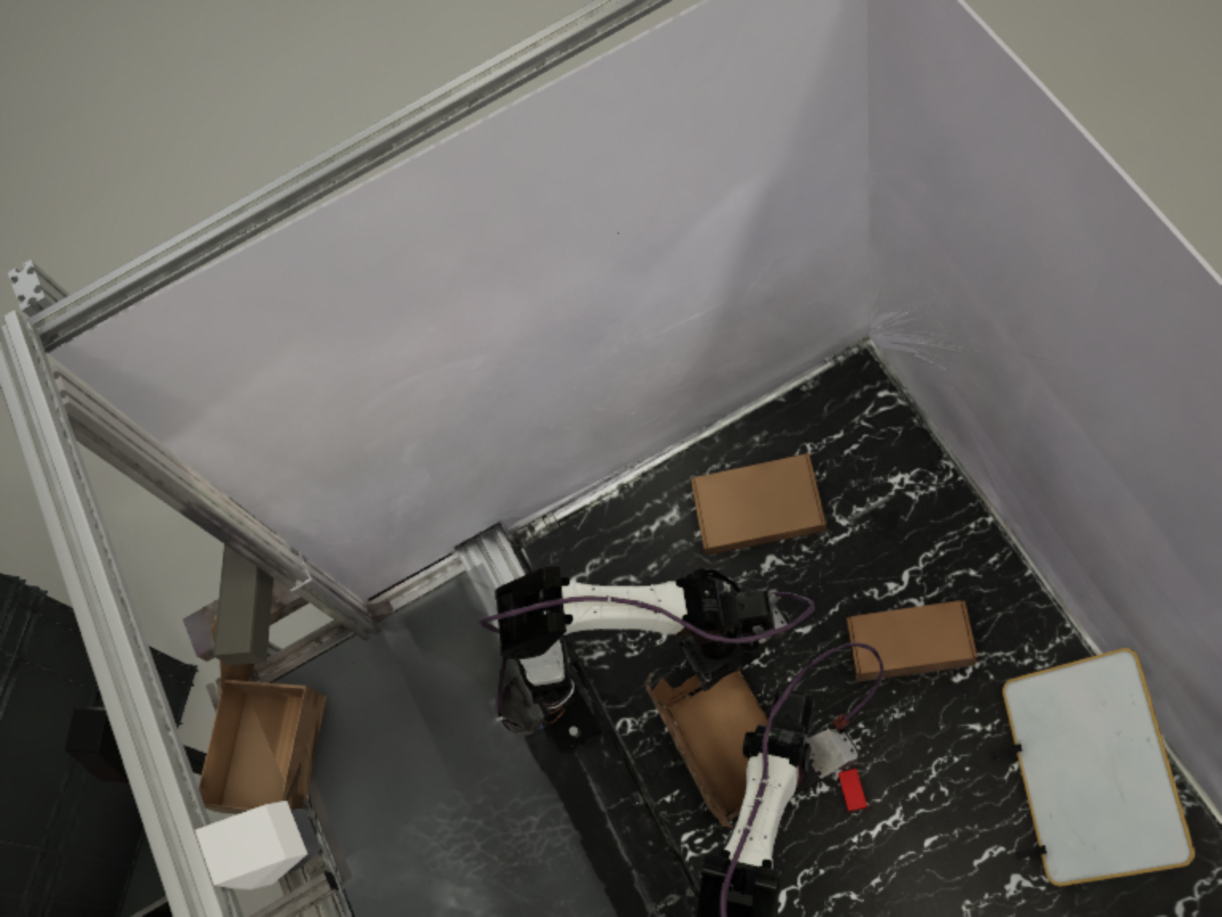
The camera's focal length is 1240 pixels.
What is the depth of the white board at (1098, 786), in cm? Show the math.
Physical size ≈ 29.9 cm
Edges: (1065, 663), (1123, 875)
Size in pixels = √((1123 - 1065)² + (875 - 663)²) = 220 px
Distance = focal length · physical size / size in pixels = 1240 · 29.9 / 220 = 168.5 cm
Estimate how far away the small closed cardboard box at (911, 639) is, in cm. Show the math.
Physical size ≈ 10.0 cm
Edges: (907, 608), (916, 673)
Size in pixels = √((916 - 907)² + (673 - 608)²) = 66 px
Distance = focal length · physical size / size in pixels = 1240 · 10.0 / 66 = 187.9 cm
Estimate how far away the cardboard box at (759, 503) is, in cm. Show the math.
Physical size ≈ 20.7 cm
Edges: (697, 516), (818, 491)
Size in pixels = √((818 - 697)² + (516 - 491)²) = 124 px
Distance = focal length · physical size / size in pixels = 1240 · 20.7 / 124 = 207.0 cm
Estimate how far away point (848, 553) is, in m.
2.05
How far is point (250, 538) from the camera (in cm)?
171.3
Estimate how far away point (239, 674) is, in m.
2.13
